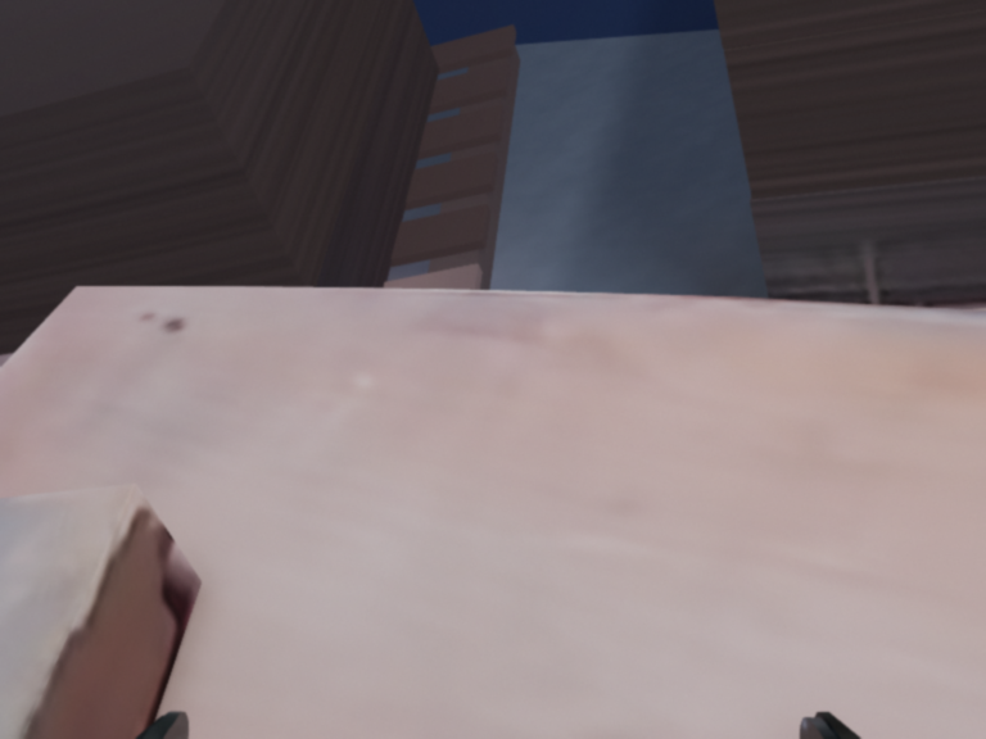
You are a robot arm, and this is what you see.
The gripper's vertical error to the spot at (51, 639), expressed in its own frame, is 73 millimetres down.
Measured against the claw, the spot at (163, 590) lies left.
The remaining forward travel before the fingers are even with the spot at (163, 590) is 196 millimetres.
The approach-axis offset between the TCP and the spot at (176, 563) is 207 millimetres.
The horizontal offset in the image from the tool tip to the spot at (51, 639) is 132 millimetres to the left.
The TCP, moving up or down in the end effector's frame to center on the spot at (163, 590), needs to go 84 millimetres down.
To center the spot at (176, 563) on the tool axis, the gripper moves 113 millimetres to the left and 79 millimetres down.
